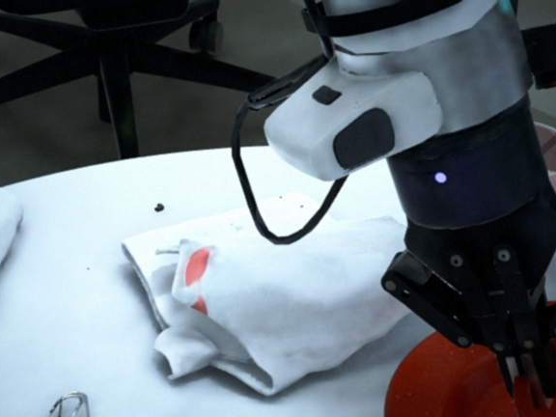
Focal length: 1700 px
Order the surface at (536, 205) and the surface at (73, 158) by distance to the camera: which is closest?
The surface at (536, 205)
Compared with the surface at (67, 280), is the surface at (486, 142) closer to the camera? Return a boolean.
True
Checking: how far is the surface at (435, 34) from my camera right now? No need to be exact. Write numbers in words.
Thirty-one inches
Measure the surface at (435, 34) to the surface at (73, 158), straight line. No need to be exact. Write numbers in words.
Eighty inches
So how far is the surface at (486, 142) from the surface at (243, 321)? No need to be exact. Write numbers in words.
Twelve inches
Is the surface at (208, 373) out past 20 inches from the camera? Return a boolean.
True
